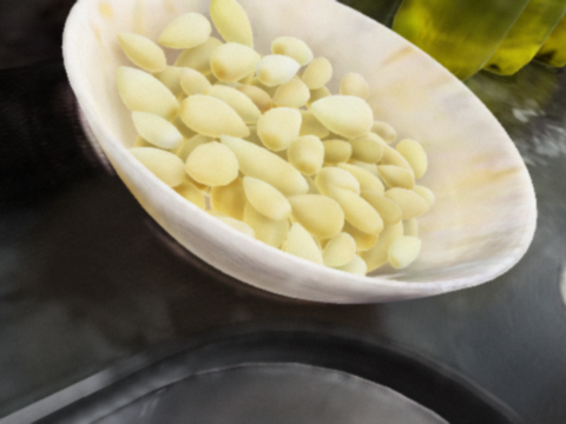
- What's the camera's distance to the garlic clove at pixel (x=317, y=73)? Roughly is fine. Reply in plain English.
- 28 cm, roughly.
- Camera-to-pixel (x=43, y=27) range? Roughly is fine. Reply in plain English.
- It's about 28 cm away.
- depth from camera for pixel (x=355, y=234)
Roughly is fine. Reply in plain English.
- 23 cm.
- Please give distance of the garlic clove at pixel (x=317, y=73) from pixel (x=100, y=85). Roughly is fine. Reply in plain English.
- 9 cm
- Between pixel (x=1, y=93) and pixel (x=100, y=85), what's closest to the camera? Reply in plain English.
- Looks like pixel (x=100, y=85).
- Give me the range from the camera to pixel (x=263, y=110). Roughly is fine. Reply in plain English.
- That's 25 cm.
- Given 20 cm, is pixel (x=250, y=378) nearer the camera than that? True or false?
- False
- How far does pixel (x=202, y=139) lie from the point of view of this shot? Roughly is fine. Reply in plain English.
- Approximately 23 cm.
